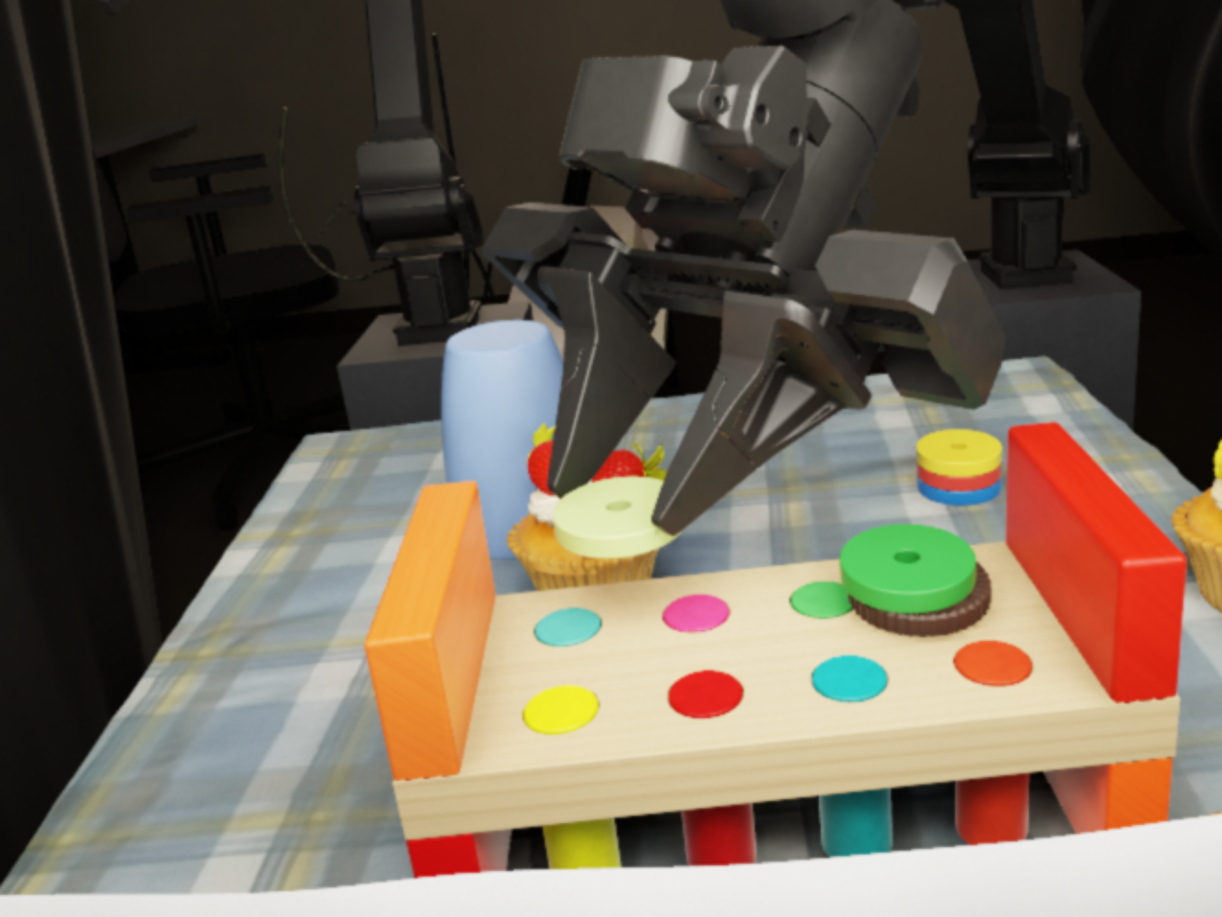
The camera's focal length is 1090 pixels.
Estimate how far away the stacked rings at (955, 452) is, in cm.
52.6
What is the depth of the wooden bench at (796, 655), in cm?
29.0
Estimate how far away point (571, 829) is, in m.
0.324
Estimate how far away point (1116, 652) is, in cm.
29.6
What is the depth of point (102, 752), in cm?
43.0
